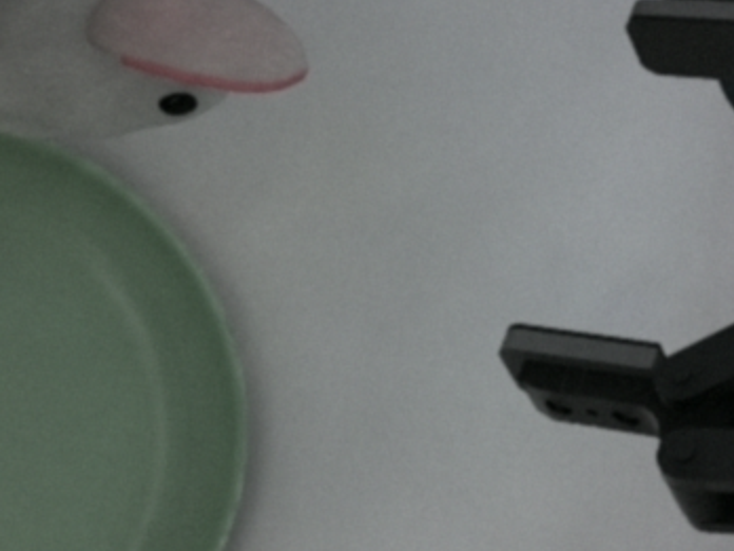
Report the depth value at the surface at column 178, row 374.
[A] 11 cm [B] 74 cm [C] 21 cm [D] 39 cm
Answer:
[B]
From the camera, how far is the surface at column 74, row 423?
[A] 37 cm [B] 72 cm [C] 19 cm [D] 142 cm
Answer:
[B]
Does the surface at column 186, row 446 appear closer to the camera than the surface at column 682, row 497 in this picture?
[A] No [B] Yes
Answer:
[A]
